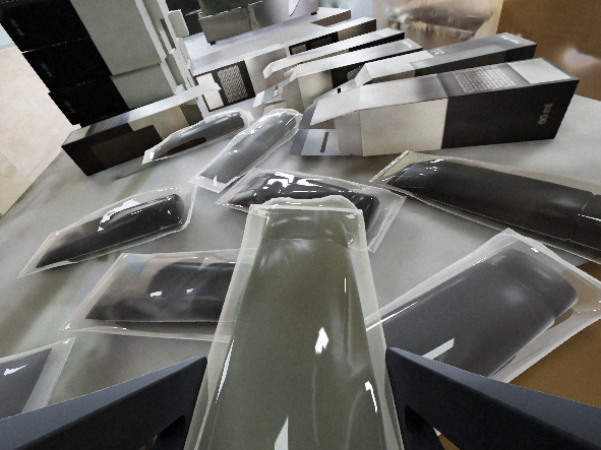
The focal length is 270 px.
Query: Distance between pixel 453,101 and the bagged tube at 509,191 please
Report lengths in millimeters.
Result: I get 102mm.
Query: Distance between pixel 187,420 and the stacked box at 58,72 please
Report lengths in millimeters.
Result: I get 524mm.
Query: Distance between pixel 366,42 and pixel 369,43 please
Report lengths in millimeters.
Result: I get 6mm.
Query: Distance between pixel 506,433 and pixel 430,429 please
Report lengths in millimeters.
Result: I get 35mm.
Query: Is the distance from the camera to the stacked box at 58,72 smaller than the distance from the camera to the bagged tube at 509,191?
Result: no
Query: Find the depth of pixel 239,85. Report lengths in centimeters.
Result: Pixel 239,85 sits about 48.5cm away.
